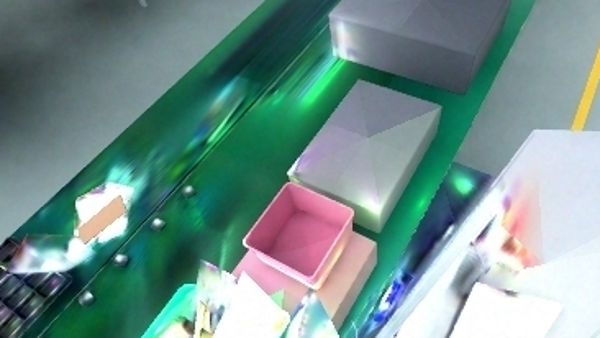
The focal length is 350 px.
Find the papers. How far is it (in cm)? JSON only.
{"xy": [245, 335], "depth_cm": 83.7}
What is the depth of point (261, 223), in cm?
89.5
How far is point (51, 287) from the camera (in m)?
1.126
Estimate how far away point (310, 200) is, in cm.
95.5
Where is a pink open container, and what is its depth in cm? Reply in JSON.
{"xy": [320, 237], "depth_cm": 98.0}
